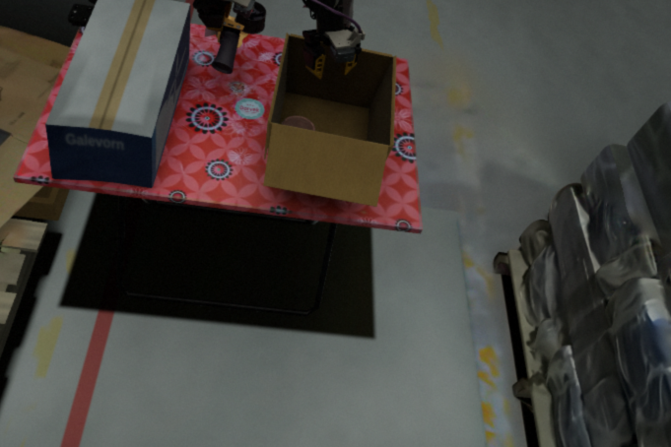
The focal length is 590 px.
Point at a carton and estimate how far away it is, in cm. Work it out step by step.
Position in the image: (126, 54)
Edge pixels: (65, 75), (176, 106)
Size in the image = sqrt((176 - 65)^2 + (106 - 75)^2) = 115 px
True size: about 26.8 cm
Depth = focal length * true size / size in the image = 590 * 26.8 / 115 = 137.5 cm
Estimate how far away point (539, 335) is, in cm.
194.9
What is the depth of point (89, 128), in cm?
117.5
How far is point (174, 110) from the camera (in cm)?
148.0
